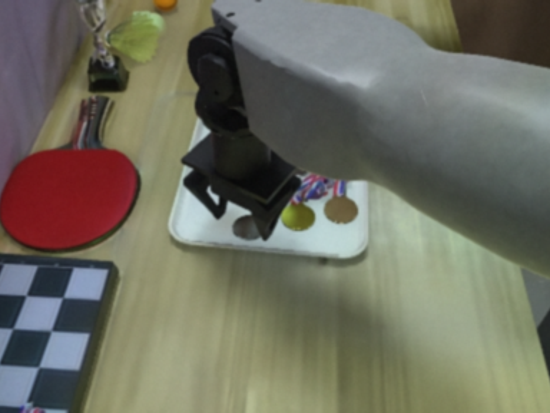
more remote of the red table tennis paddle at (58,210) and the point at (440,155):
the red table tennis paddle at (58,210)
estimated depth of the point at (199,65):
468 mm
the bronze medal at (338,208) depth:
686 mm
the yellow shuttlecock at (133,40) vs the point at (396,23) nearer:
the point at (396,23)
